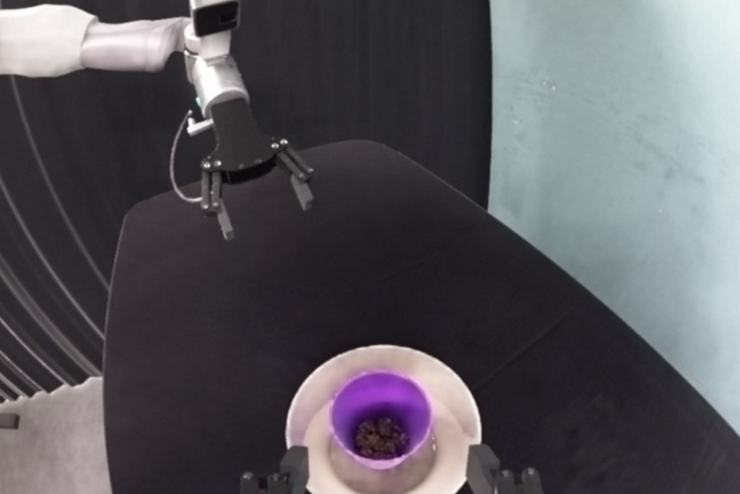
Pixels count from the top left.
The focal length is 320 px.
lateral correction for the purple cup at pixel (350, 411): left
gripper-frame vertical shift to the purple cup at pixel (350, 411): down by 10 millimeters
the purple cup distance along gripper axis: 93 millimeters
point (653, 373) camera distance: 255 millimeters
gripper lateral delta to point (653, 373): right by 321 millimeters
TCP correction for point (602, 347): right by 259 millimeters and up by 1 millimeter
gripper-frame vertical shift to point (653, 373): down by 36 millimeters
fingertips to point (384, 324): 221 millimeters
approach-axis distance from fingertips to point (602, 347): 176 millimeters
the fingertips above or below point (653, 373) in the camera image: below
